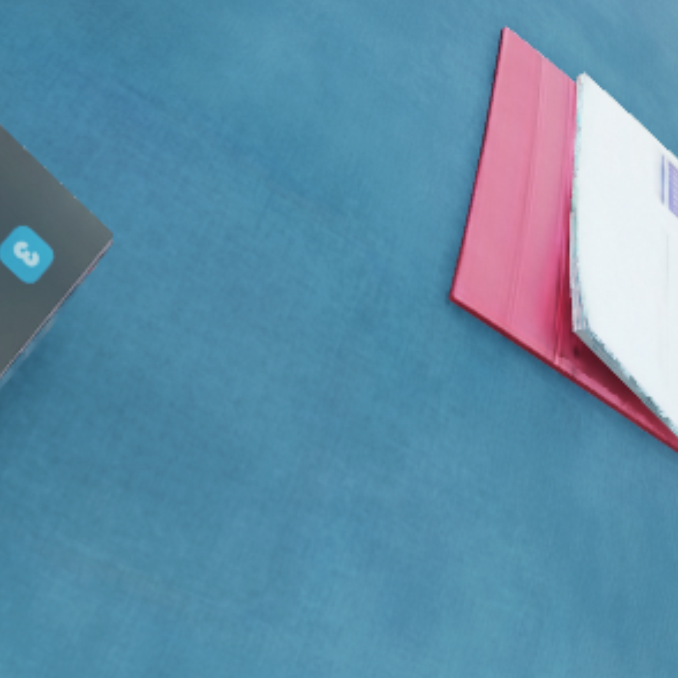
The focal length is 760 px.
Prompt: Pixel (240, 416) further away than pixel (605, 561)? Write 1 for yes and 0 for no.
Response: 0

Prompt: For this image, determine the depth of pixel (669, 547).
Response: 15.8 inches

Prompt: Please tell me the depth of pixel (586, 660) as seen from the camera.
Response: 13.6 inches

